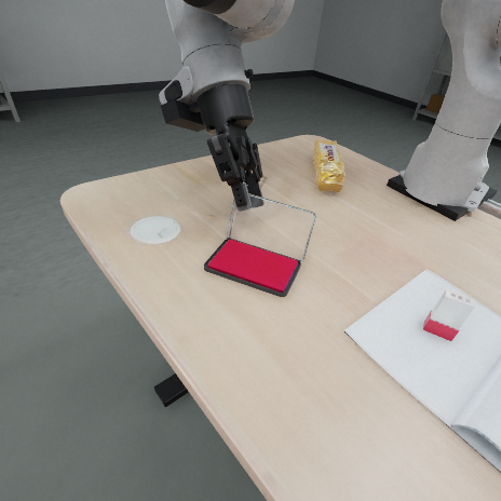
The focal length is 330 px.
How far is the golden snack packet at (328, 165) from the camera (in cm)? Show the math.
Actual size ≈ 6.6 cm
Edges: (314, 165), (344, 165)
Apparent size = 344 - 314 = 30 px
Depth = focal length × actual size / apparent size = 330 × 6.6 / 30 = 72.6 cm
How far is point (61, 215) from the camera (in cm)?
167.4
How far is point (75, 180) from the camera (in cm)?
194.2
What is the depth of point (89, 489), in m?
0.830
